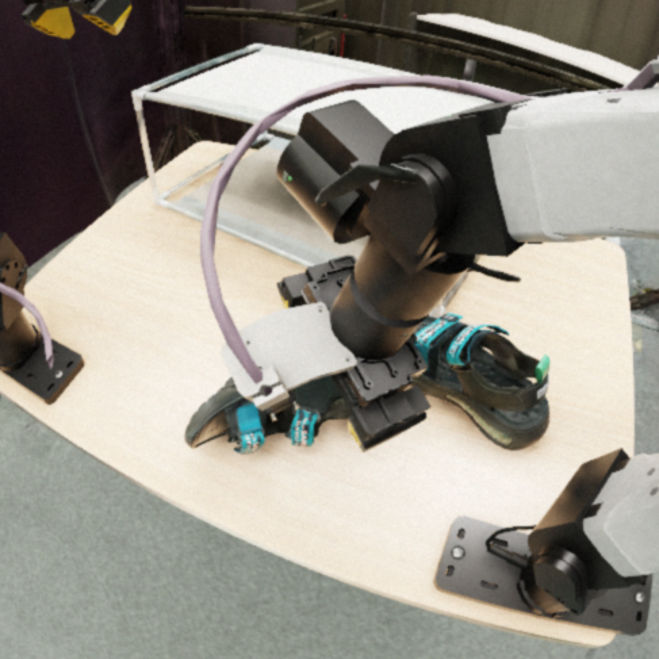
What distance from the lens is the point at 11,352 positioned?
468 millimetres

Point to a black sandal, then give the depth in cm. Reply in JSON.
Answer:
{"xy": [482, 390], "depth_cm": 41.4}

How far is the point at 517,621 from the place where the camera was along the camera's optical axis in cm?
32.0

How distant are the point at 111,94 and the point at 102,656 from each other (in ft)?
6.09

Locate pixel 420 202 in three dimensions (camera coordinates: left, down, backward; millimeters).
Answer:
(-35, -50, -182)

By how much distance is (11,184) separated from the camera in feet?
4.60

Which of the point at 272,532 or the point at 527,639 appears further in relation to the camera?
the point at 527,639

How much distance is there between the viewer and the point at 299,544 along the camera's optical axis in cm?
37.6

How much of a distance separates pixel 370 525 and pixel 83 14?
0.59 meters

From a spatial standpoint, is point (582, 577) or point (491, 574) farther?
point (491, 574)

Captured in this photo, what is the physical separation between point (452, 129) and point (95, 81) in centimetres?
188.3

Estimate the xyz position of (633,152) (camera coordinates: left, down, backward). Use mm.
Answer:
(-96, -57, -124)

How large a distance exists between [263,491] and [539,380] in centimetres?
26.3

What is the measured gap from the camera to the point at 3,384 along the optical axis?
479 mm

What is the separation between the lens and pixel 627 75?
1505 millimetres

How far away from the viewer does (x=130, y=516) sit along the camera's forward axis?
3.254 ft

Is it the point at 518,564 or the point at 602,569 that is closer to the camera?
the point at 602,569

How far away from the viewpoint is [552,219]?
0.517 feet
